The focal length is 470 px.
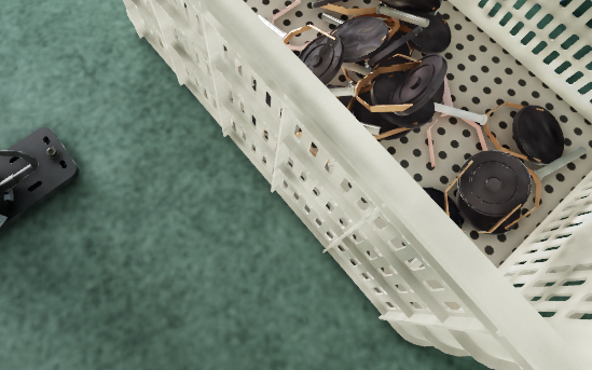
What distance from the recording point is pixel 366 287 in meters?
0.483

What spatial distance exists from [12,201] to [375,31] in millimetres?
417

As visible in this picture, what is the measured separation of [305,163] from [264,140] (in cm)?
8.7

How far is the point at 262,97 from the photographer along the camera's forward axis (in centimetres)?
33.7

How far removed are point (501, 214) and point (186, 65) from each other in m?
0.356

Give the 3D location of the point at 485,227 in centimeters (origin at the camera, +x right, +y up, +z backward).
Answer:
(19.3, -4.0, -50.8)

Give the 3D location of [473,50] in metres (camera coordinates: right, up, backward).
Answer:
(0.215, 0.166, -0.571)

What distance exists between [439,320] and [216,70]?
24.1cm

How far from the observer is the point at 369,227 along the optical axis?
337 millimetres

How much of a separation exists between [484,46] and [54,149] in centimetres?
51.2

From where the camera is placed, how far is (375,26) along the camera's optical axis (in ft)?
1.607

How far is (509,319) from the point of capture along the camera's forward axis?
0.223 meters

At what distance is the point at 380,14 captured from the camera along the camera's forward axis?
1.673 ft

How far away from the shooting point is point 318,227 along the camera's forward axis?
48.1 cm

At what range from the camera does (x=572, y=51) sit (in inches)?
19.90

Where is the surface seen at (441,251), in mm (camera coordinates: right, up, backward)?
(66, -29, -228)

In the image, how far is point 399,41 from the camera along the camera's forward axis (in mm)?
452
